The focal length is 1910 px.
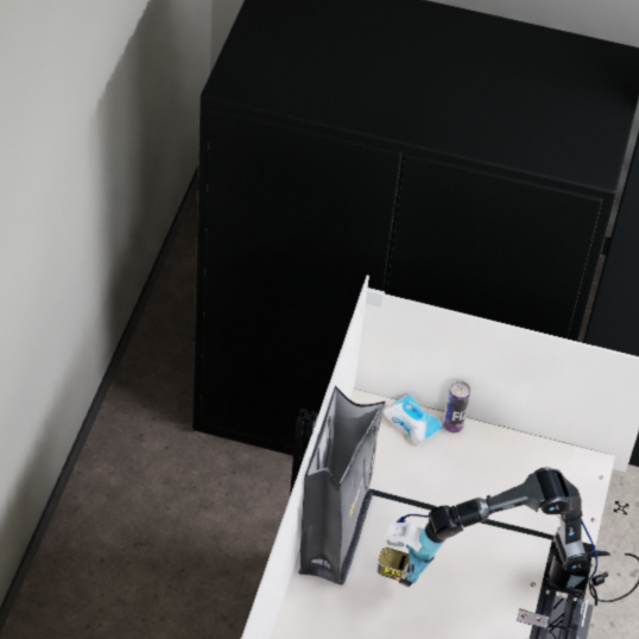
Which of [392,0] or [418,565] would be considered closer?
[418,565]

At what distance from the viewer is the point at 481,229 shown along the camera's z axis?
4.959m

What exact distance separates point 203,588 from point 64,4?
185.2 centimetres

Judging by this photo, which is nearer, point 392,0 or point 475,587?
point 475,587

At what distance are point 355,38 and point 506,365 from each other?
3.176ft

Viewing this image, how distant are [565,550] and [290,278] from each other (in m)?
1.188

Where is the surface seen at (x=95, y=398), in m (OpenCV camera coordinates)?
(-0.695, 0.245, 5.919)

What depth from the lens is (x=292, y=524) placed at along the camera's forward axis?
4.436 metres

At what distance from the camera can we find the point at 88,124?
16.702 feet

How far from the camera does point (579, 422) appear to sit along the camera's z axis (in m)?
4.940

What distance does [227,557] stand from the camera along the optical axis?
18.579 feet

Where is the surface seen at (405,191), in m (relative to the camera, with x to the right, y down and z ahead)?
(0.223, -0.330, 4.930)

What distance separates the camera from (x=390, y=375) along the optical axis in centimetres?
500.9

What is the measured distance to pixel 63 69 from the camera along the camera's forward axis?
4.741 metres

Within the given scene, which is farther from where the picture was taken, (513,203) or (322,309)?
(322,309)

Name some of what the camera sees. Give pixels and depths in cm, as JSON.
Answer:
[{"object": "dark grey bag", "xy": [342, 482], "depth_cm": 439.7}, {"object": "purple black can", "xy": [454, 406], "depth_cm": 492.3}]

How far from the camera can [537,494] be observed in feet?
14.377

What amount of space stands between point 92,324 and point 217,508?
0.678m
